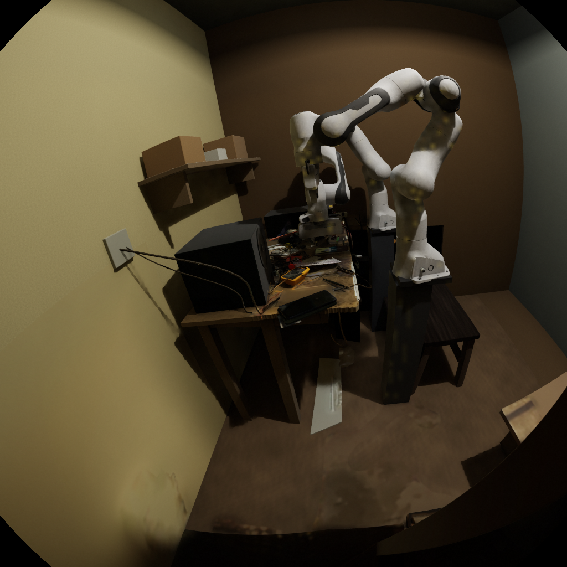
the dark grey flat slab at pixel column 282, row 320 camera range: 0.768 metres.
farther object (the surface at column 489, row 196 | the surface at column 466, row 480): The surface at column 489, row 196.
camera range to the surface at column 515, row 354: 1.098 metres.
